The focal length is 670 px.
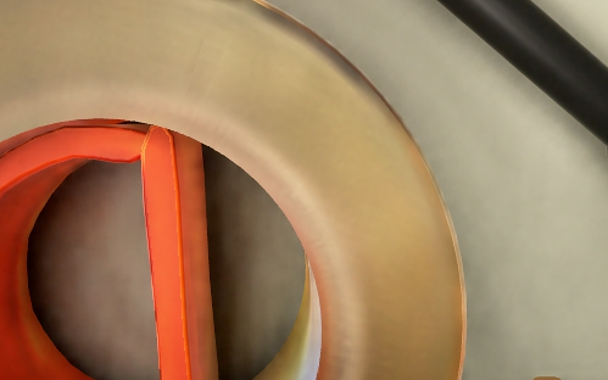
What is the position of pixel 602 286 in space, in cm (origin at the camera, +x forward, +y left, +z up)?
(16.9, -7.5, -2.4)

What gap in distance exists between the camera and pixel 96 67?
10.9cm

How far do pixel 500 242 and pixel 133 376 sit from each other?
0.324ft

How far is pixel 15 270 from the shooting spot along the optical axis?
15.5 cm

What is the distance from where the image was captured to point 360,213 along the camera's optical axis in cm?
11.3

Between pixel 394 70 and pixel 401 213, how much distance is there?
0.190 feet

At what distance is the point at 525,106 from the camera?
0.535 feet

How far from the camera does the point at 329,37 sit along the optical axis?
0.160 metres

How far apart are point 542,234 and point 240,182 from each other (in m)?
0.076

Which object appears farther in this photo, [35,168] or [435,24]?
[435,24]

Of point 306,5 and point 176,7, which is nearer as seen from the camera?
point 176,7

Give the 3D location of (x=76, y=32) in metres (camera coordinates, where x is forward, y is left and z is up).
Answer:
(0.108, 0.037, 0.026)

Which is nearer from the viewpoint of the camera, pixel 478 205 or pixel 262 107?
pixel 262 107

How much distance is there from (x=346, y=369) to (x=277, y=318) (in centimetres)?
5.4

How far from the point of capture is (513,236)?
6.58 inches

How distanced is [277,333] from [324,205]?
0.066m

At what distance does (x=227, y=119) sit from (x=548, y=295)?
10.2cm

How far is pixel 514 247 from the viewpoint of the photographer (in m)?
0.168

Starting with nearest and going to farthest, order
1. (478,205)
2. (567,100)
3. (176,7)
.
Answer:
1. (176,7)
2. (567,100)
3. (478,205)

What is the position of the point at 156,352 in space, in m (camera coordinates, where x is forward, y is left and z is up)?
(0.169, 0.038, -0.041)

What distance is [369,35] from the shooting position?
160mm

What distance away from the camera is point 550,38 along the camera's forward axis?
0.141 metres

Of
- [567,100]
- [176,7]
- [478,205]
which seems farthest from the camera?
[478,205]
